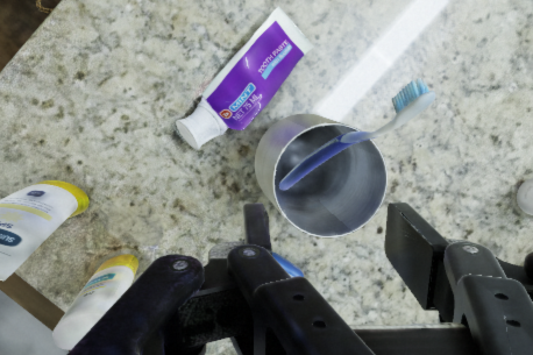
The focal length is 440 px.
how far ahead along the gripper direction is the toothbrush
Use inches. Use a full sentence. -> The approach depth from the fingertips to the toothbrush is about 2.9 inches.
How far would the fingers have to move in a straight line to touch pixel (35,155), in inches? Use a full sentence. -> The distance from the fingertips to pixel (35,155) is 12.2 inches.
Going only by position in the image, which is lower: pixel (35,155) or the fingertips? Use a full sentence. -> In the image, the fingertips appear lower than pixel (35,155).
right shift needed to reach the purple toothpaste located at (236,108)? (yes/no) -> No
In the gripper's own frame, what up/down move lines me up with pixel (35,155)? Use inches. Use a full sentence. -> For the arm to point straight at pixel (35,155), its up/down shift in the gripper's frame is 1.4 inches down.
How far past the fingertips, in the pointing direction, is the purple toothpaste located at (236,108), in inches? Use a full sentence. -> In the gripper's forward direction, the gap from the tips to the purple toothpaste located at (236,108) measures 8.8 inches.
